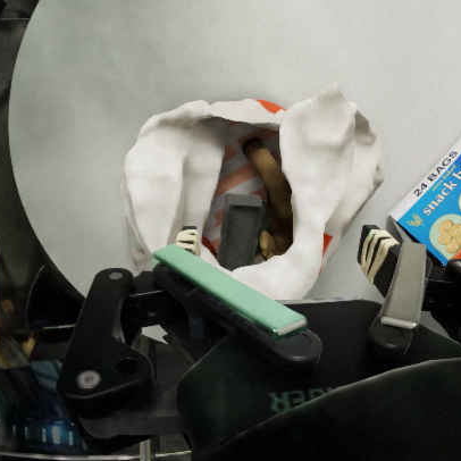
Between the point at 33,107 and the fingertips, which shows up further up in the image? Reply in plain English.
The point at 33,107 is further up in the image.
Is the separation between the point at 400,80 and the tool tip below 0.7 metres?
Yes
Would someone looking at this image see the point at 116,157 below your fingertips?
No.
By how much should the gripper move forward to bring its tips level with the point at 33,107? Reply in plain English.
I'd say 0.232 metres.
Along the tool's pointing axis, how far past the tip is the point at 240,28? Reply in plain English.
Roughly 0.259 metres ahead of the tips.
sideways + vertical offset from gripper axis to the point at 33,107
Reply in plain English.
You'd move 0.278 metres to the left and 0.072 metres up.
